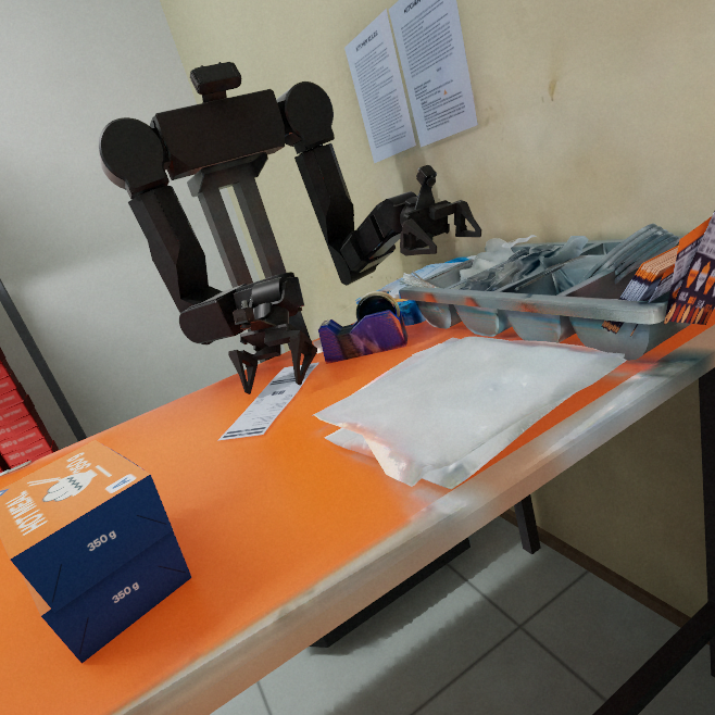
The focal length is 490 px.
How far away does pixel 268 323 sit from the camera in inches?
32.88

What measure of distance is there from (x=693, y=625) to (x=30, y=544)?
1047mm

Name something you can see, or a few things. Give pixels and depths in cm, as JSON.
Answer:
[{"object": "tape roll", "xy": [366, 303], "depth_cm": 91.1}, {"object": "white paper receipt", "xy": [258, 419], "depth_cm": 77.4}, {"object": "food box", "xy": [86, 528], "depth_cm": 39.7}]

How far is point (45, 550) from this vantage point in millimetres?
378

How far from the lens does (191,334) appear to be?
3.573 feet

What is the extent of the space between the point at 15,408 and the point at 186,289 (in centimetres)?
146.2

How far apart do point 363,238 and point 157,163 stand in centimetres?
45.8

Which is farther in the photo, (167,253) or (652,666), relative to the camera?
(167,253)

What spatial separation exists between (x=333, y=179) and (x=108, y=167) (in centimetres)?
48.9

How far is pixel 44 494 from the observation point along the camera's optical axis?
0.453 m

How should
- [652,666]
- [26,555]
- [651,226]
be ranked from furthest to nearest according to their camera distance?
1. [652,666]
2. [651,226]
3. [26,555]

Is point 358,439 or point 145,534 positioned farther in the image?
point 358,439

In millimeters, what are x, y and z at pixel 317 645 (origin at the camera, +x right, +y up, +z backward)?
(-102, -743, -1240)

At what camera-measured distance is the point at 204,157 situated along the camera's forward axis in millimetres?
1033

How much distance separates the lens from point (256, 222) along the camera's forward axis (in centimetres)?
123.4

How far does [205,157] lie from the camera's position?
3.393ft

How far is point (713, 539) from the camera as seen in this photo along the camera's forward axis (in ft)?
2.777

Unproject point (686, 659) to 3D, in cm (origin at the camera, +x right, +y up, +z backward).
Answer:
(57.0, -52.2, -83.8)
